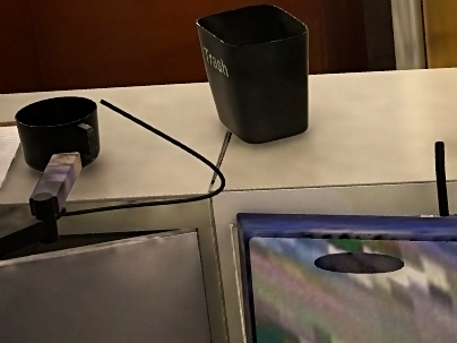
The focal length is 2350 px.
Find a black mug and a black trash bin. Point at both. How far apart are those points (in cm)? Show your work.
Black mug: pixel (54, 135), depth: about 357.7 cm
Black trash bin: pixel (238, 44), depth: about 376.7 cm
Difference across the image: about 30.6 cm
Depth difference = 376.7 - 357.7 = 19.0 cm
Straight-line distance = sqrt(difference across the image^2 + depth difference^2) = sqrt(30.6^2 + 19.0^2) = 36.0 cm
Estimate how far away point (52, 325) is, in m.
3.533
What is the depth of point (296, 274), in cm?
344.1
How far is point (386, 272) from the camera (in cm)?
340.2
